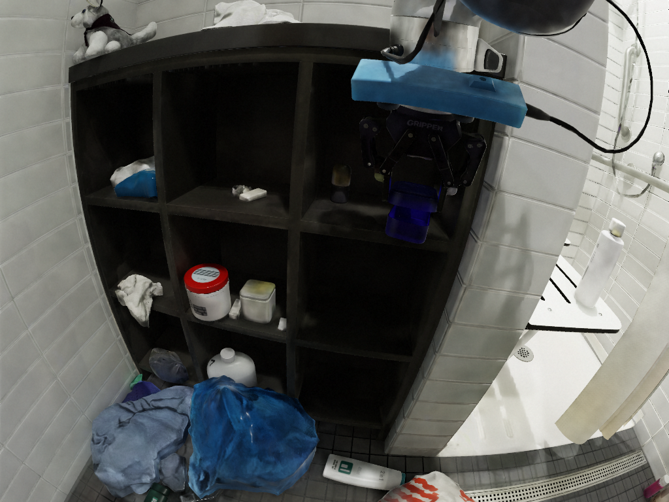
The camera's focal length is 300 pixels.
Estimate the distance that separates the tub @ (213,305) and the surface at (660,311).
[A] 103 cm [B] 154 cm [C] 68 cm

A

From the camera's point of view, is the surface at (597,190) or the blue soap box @ (400,190) farther away?
[A] the surface at (597,190) [B] the blue soap box @ (400,190)

A

Looking at this photo, what's the depth of the square jar @ (262,304)?
[A] 17 cm [B] 31 cm [C] 57 cm

C

Give me the range from the camera to the tub @ (213,305).
[A] 56 cm [B] 29 cm

A

